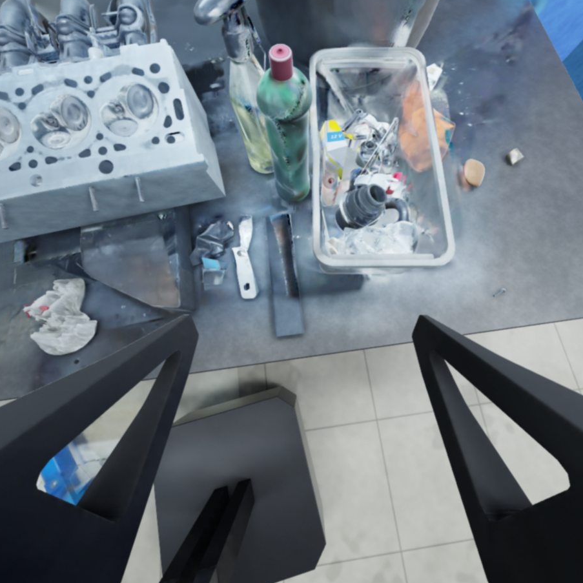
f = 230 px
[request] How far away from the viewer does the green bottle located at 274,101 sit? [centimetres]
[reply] 25.9
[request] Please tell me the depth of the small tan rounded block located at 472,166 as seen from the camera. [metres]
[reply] 0.423
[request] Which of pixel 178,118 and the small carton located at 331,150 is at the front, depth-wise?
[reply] pixel 178,118
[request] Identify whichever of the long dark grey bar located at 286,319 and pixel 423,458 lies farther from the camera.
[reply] pixel 423,458
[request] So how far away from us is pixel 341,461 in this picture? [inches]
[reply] 45.5
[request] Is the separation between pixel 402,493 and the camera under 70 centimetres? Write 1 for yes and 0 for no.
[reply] 0
